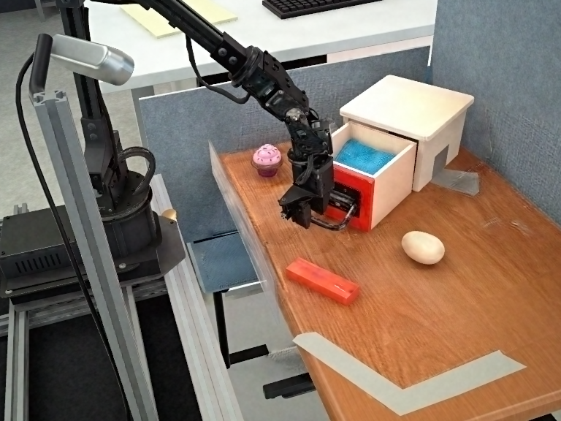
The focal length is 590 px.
Distance (the red box at (339, 288), the beige egg at (428, 248)): 0.13 meters
the beige egg at (428, 248) camera depth: 0.75 meters
the red box at (339, 288) camera distance: 0.72 meters
